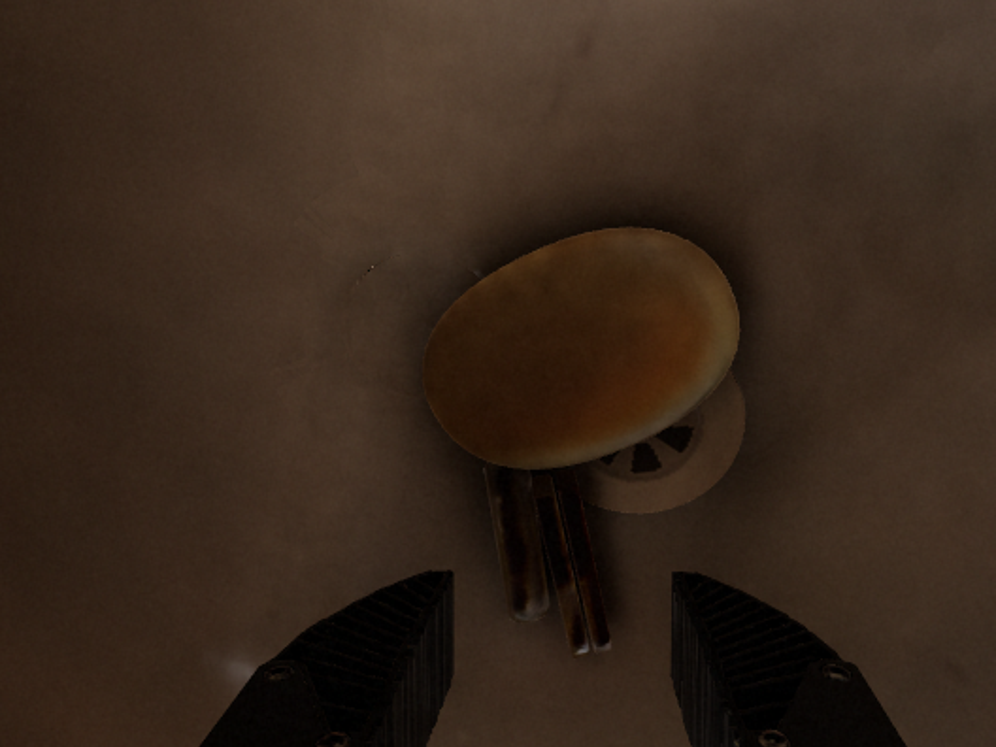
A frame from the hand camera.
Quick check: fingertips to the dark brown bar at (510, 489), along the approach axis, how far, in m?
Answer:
0.014 metres
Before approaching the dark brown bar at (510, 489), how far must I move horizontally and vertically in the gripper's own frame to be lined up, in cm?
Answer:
Left by 1.4 centimetres, then up by 2.8 centimetres
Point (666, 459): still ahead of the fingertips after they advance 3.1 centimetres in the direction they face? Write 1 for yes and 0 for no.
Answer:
0
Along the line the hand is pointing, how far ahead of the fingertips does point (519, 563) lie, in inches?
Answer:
0.8 inches
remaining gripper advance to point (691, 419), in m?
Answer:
0.017 metres
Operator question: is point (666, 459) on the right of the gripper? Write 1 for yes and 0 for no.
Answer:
1
